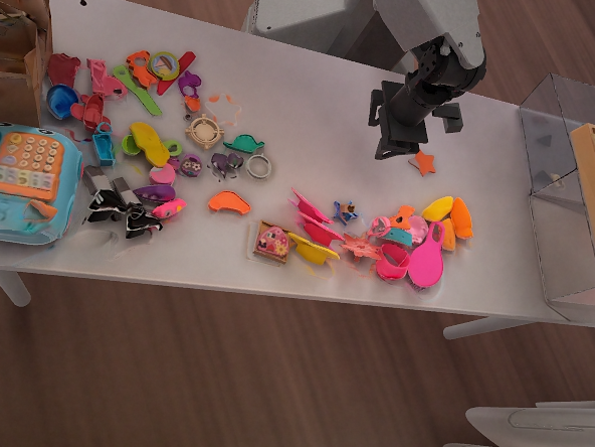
[request] The clear storage box near [545, 120] — depth? Use mm.
[reply] 1037 millimetres.
[request] State how much farther from the camera the black toy near [100, 186] is than the blue toy phone near [9, 189]. Use mm.
[reply] 107 millimetres.
[request] Please report the distance between the lens and the wooden box near [584, 162]. Use mm.
[reply] 927 millimetres.
[request] Is the spot at [7, 90] at a shallower depth than the spot at [283, 13]?
[reply] Yes.
